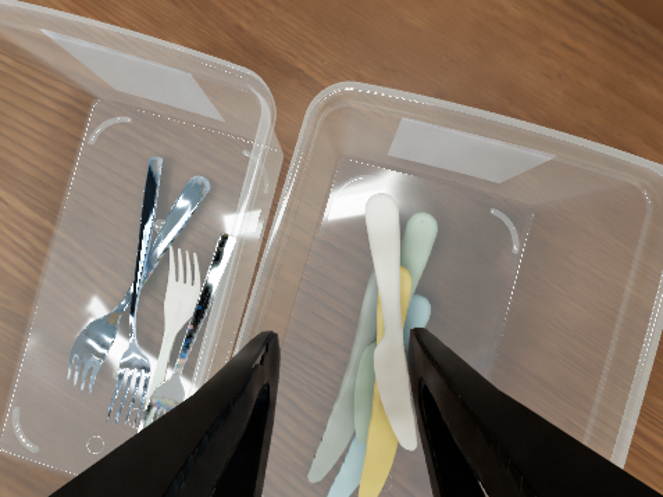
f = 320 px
Operator: Q: distance between the light grey knife at column 335, row 444 and the white knife at column 384, row 239?
Robot: Approx. 159 mm.
Operator: Can you see whether the white fork at column 178, row 310 or the white knife at column 384, row 239 is farther from the camera?
Robot: The white fork.
Operator: From where this photo was taken, how far away is the pale green knife at column 421, row 224?
Robot: Approx. 225 mm.
